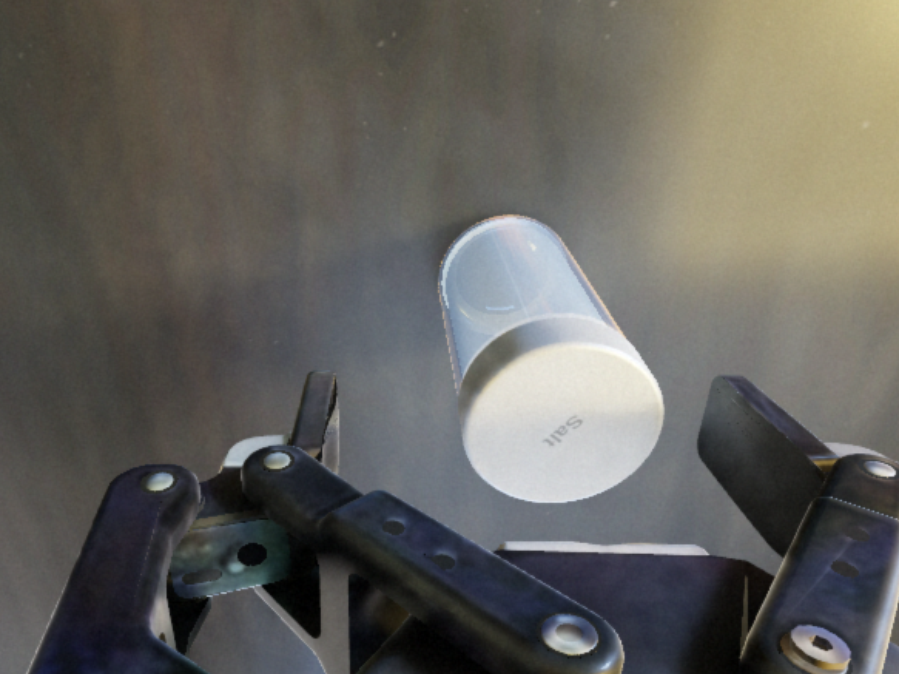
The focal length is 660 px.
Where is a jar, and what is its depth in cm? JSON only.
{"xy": [514, 273], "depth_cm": 17.1}
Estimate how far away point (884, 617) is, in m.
0.075
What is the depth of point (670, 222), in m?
0.214
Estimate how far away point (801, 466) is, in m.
0.120
